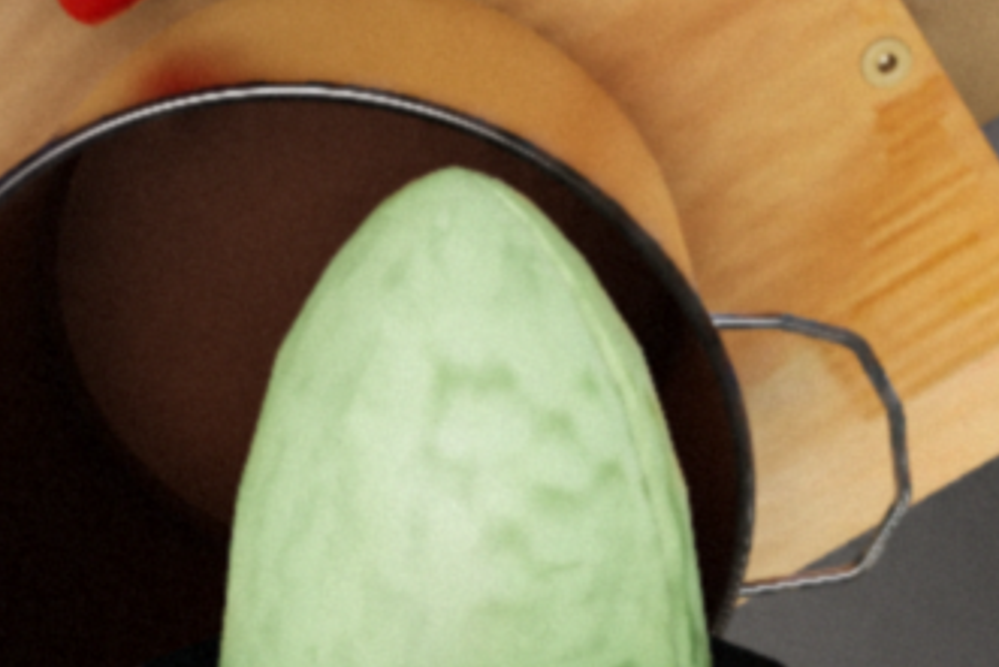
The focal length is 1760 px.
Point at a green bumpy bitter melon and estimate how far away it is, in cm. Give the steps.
Pixel: (436, 635)
Opposite edges: (229, 563), (699, 588)
Span in the image = √((699 - 229)² + (588 - 563)²) = 471 px
Physical span ≈ 3.9 cm
Depth = focal length · physical span / span in the image = 1760 · 3.9 / 471 = 14.6 cm
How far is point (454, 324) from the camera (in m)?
0.135
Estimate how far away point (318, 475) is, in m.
0.137
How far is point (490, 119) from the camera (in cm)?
18.5
